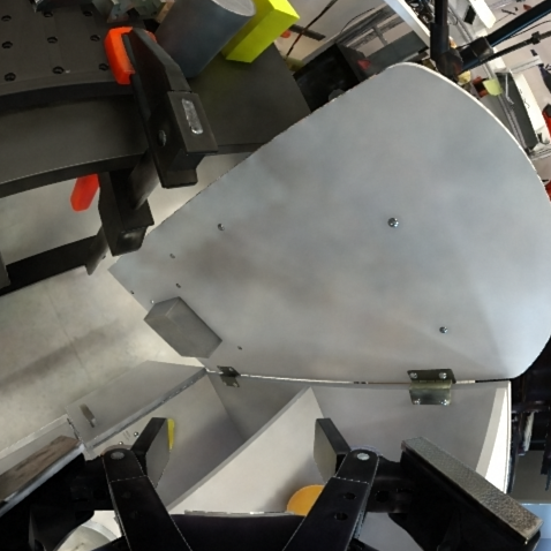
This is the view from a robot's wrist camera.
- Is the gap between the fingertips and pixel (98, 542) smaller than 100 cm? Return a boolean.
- true
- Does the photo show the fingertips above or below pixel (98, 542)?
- above
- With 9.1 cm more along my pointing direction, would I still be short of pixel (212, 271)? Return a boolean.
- true
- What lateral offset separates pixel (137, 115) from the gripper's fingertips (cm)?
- left by 6 cm
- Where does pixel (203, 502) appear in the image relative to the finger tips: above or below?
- below
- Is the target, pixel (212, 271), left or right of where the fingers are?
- left
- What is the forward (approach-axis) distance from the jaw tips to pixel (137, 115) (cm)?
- about 1 cm
